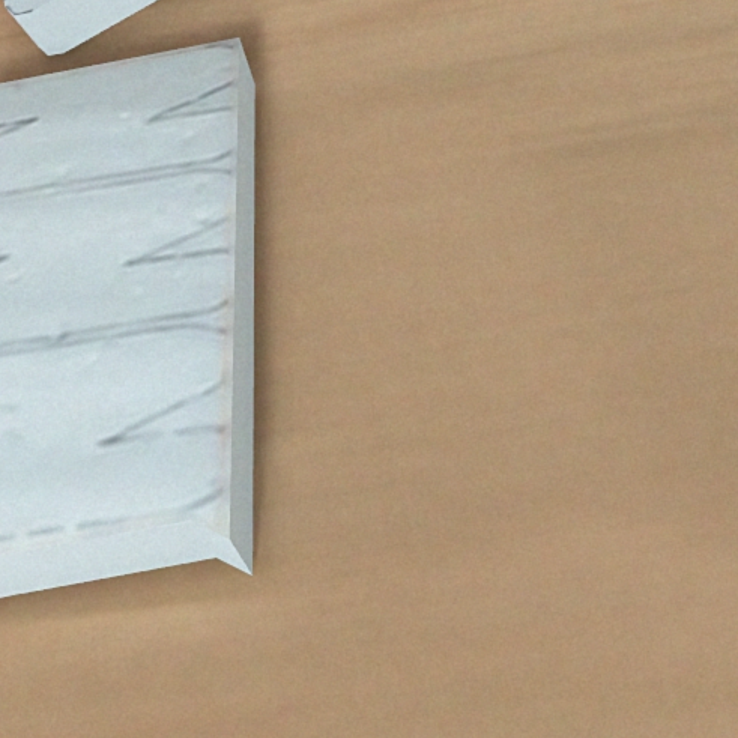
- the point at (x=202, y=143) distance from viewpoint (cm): 20.4
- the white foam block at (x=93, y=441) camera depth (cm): 16.6
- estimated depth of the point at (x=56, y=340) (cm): 18.0
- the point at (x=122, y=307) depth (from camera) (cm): 18.2
